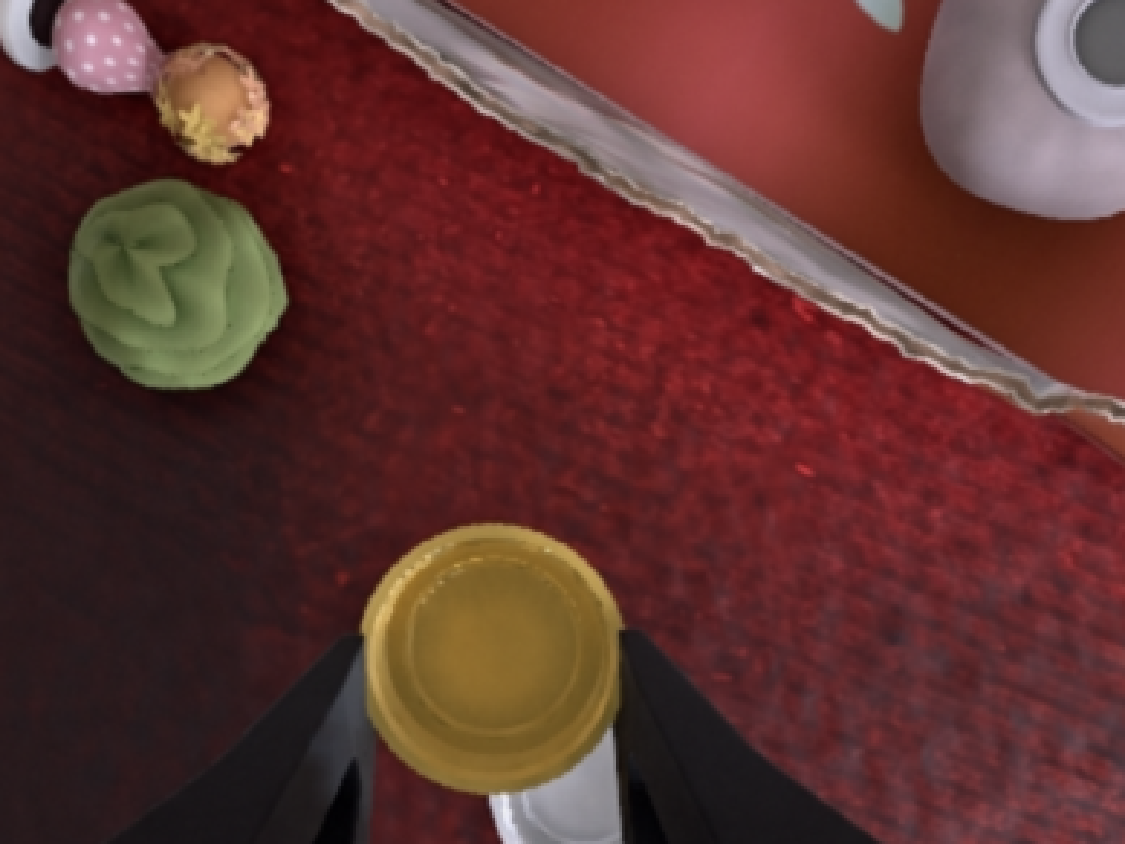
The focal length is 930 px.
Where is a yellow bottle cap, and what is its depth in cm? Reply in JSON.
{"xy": [487, 666], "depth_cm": 12.1}
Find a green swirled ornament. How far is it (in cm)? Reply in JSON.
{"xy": [172, 302], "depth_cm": 16.0}
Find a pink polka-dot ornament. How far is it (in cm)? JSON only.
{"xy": [218, 122], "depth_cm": 17.5}
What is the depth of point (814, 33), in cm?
18.6
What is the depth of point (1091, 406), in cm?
13.2
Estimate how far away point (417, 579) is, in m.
0.121
